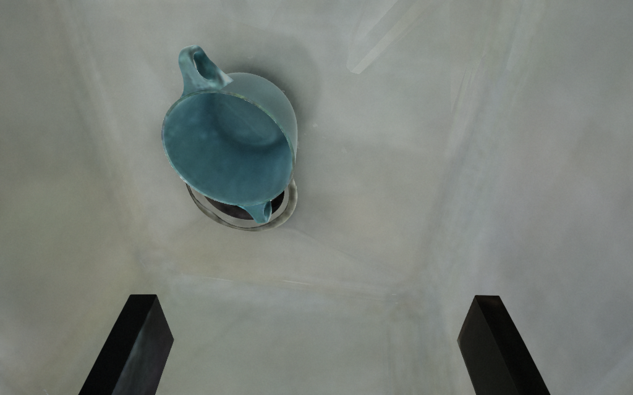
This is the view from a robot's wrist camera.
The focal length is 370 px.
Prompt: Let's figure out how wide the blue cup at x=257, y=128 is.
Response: 3.8in

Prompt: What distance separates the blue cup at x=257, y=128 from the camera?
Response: 12.7in

